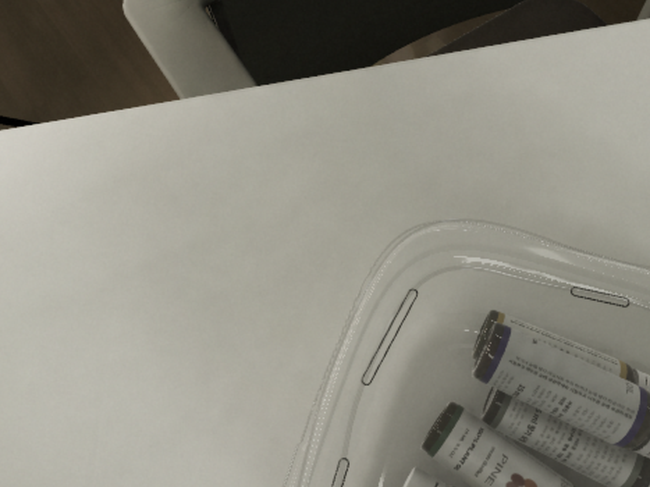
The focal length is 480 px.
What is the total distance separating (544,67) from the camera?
0.881 ft

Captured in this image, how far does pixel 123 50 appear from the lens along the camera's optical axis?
4.402 feet

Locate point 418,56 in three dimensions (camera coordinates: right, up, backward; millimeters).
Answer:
(241, 463, -1218)

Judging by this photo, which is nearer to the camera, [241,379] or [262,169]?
[241,379]

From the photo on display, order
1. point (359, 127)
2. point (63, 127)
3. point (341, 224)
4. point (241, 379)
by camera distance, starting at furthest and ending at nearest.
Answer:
point (63, 127) > point (359, 127) > point (341, 224) > point (241, 379)

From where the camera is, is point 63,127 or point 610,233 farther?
point 63,127

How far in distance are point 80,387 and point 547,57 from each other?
29.8 cm

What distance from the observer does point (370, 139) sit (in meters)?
0.265

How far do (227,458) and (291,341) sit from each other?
0.057 metres

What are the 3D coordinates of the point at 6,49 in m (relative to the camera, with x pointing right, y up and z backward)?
(-0.798, 0.488, -1.391)

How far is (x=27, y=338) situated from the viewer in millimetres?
247

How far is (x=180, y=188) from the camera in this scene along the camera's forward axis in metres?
0.269

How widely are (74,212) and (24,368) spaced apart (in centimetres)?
8.1

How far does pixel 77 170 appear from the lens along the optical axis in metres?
0.282

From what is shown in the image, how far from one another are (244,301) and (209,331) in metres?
0.021

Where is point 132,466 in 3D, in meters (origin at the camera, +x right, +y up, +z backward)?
(-0.082, -0.098, -0.216)

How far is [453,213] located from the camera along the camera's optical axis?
0.241 meters

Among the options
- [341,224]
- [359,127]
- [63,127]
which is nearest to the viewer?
[341,224]

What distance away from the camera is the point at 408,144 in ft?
0.856

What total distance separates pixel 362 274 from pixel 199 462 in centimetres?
11.1

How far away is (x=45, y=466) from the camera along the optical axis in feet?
0.728

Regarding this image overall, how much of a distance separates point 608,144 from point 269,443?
8.97 inches

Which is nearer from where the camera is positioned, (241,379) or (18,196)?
(241,379)
